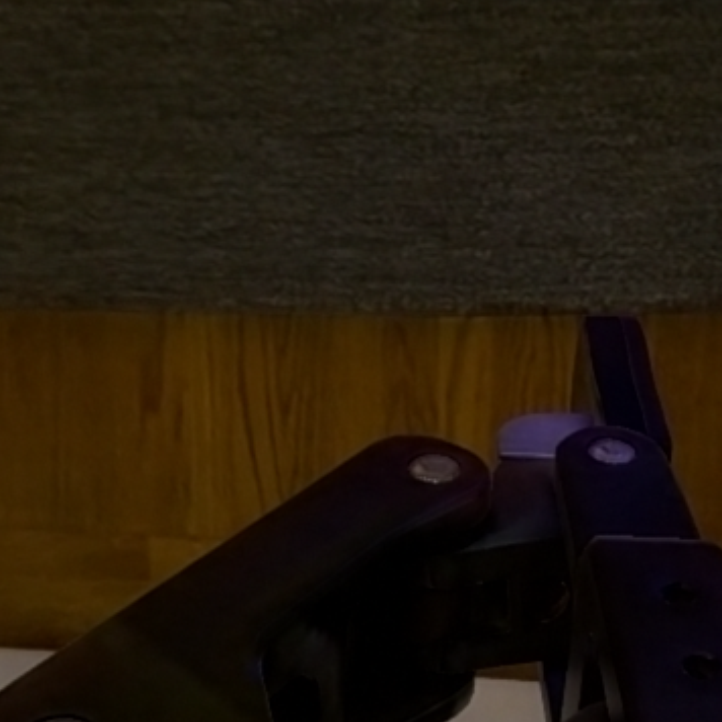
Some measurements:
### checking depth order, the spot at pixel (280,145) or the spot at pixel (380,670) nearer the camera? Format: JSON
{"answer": "spot at pixel (380,670)"}

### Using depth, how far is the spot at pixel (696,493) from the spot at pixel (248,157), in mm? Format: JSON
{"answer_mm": 536}

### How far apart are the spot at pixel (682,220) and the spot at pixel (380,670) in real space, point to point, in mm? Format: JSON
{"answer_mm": 1002}

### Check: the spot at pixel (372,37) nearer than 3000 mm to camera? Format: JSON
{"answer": true}

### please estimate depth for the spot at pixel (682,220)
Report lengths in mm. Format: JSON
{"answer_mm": 1072}

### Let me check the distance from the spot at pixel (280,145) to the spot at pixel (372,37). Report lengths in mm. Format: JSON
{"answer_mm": 132}

